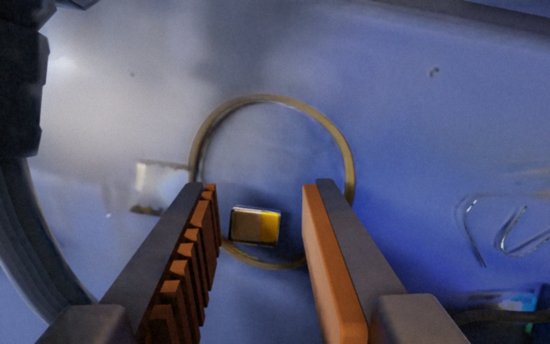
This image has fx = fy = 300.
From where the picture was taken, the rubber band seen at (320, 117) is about eight centimetres away.
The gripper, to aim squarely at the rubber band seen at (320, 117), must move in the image up.
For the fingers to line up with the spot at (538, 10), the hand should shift six centimetres to the right.
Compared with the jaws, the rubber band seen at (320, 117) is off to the right.
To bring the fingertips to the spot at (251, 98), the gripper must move zero centimetres to the left, two centimetres up and two centimetres forward.
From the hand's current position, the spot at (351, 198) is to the right.
